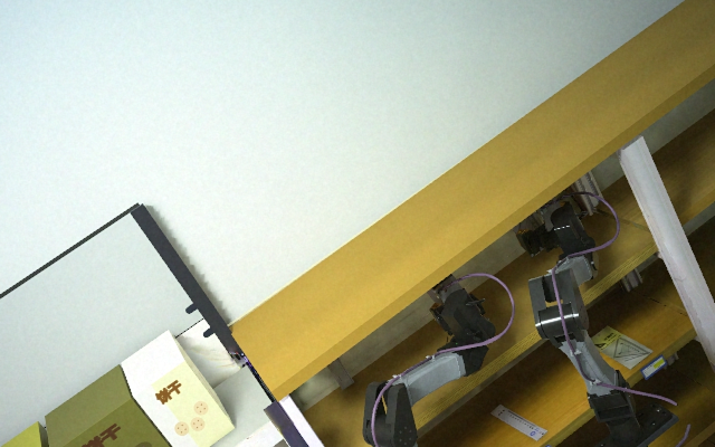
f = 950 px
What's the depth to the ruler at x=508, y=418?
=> 2.36 meters or so.
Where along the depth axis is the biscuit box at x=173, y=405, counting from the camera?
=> It's 1.96 meters away.
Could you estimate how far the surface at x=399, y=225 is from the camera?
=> Estimated at 2.22 meters.
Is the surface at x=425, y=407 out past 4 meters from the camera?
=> No
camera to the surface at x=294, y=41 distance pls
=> Roughly 2.14 meters from the viewpoint.
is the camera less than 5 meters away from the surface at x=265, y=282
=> Yes
